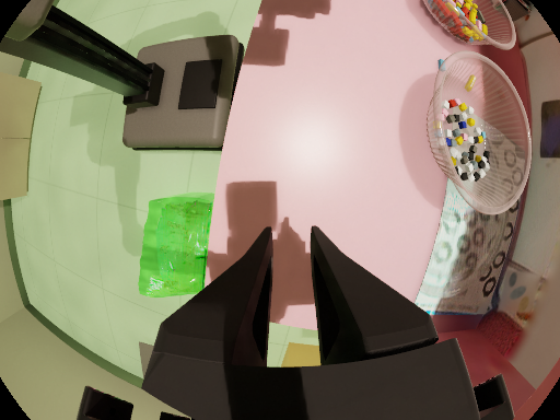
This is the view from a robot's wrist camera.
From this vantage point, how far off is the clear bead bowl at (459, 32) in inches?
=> Somewhere near 5.8 in.
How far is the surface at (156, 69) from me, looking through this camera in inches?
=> That's 24.8 in.
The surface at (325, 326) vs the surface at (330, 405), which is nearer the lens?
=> The surface at (330, 405), by the look of it.
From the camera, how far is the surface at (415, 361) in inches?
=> Maybe 1.3 in.
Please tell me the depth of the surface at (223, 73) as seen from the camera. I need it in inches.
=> Estimated at 27.3 in.
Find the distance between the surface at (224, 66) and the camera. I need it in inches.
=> Around 27.1 in.
